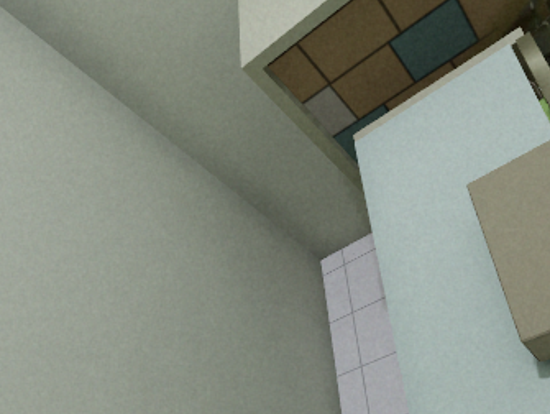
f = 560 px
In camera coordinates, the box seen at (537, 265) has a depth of 87 centimeters.
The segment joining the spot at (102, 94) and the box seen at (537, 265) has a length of 172 centimeters.
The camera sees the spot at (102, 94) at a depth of 216 centimeters.
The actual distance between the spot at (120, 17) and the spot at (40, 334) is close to 110 centimeters.
